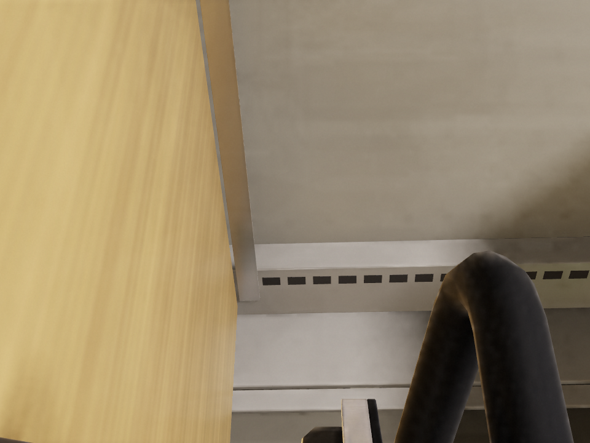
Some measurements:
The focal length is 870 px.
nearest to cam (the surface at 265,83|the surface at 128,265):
The surface at 128,265
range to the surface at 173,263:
0.497 m
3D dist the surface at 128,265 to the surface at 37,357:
0.126 m
